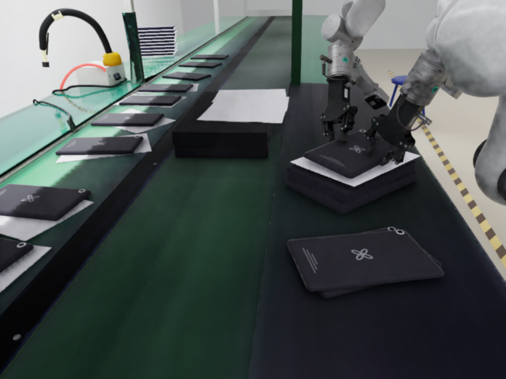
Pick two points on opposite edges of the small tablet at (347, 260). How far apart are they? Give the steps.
Actual span ≈ 20.7 cm
Edges: (296, 265), (427, 253)
Span in pixels = √((427 − 296)² + (265 − 253)²) = 132 px
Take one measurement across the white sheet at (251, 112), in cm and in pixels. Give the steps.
Actual span ≈ 22.7 cm
Edges: (205, 111), (284, 114)
Span in pixels = √((284 − 205)² + (114 − 111)²) = 79 px
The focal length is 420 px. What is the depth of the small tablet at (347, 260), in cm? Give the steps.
Distance from the camera = focal length × actual span / span in pixels = 420 × 20.7 / 132 = 65.9 cm
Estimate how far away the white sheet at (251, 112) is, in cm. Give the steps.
Distance from the camera = focal length × actual span / span in pixels = 420 × 22.7 / 79 = 120.7 cm
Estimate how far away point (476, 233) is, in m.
2.118
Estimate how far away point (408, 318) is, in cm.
55.1
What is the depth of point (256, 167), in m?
1.014
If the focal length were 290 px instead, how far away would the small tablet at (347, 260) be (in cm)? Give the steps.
Distance from the camera = focal length × actual span / span in pixels = 290 × 20.7 / 132 = 45.5 cm
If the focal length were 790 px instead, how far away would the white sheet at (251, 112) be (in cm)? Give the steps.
Distance from the camera = focal length × actual span / span in pixels = 790 × 22.7 / 79 = 227.0 cm
